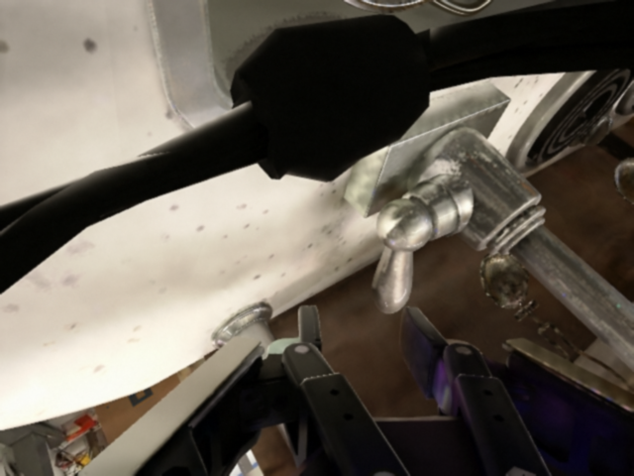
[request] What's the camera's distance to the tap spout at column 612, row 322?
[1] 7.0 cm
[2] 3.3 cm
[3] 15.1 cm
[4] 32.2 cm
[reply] 3
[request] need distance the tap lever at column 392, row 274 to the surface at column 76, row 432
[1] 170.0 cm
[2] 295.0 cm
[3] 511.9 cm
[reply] 1
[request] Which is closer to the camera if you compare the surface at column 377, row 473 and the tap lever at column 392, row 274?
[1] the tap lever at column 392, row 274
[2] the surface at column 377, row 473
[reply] 2
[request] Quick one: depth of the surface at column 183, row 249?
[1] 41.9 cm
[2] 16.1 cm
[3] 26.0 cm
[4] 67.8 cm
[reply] 2
